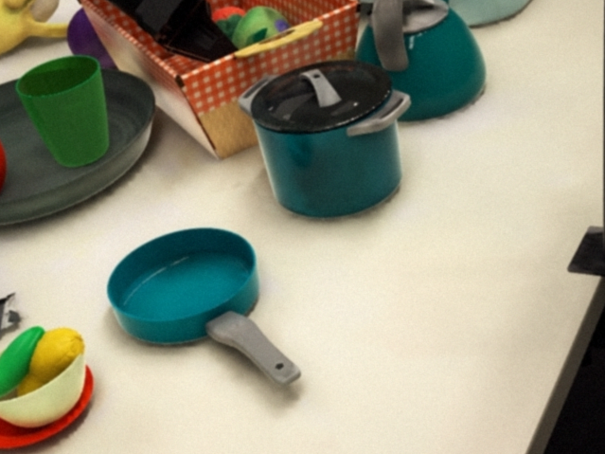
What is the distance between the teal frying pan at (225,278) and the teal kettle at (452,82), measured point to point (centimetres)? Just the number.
28.1
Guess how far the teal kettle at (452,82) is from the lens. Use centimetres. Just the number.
108.0
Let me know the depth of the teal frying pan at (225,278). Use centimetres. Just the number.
94.7
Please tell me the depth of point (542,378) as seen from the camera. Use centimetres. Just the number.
79.3
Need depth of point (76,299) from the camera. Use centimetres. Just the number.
96.6
